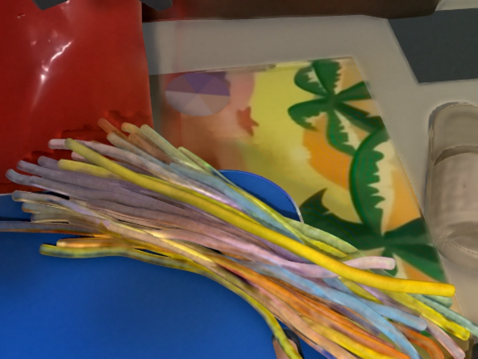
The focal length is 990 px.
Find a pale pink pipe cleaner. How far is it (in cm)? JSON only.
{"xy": [173, 233], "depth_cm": 73.6}
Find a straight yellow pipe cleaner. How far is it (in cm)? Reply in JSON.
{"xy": [179, 195], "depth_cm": 73.2}
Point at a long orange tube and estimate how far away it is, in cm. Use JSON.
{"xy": [318, 319], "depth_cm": 67.8}
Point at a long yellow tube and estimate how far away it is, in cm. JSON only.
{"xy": [265, 313], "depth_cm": 70.9}
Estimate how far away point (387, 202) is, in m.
1.13
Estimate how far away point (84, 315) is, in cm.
72.1
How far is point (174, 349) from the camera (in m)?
0.70
